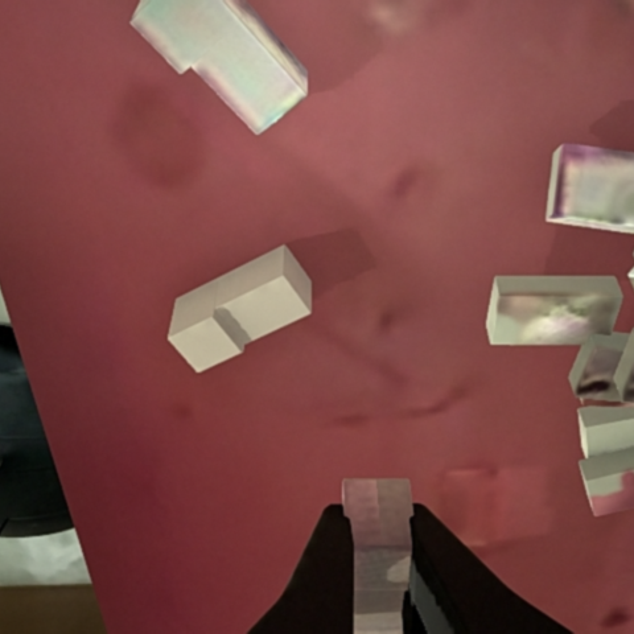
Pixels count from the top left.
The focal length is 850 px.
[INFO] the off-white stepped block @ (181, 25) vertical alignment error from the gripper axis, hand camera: Up: 7.1 centimeters
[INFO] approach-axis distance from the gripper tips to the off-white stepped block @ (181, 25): 2.3 centimeters
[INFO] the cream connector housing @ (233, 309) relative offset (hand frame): Left: 2.3 centimeters, up: 2.2 centimeters, forward: 3.3 centimeters
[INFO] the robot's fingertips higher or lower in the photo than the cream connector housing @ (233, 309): Lower
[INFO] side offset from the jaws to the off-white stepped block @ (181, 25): Left: 2.7 centimeters
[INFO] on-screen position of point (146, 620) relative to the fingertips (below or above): Below
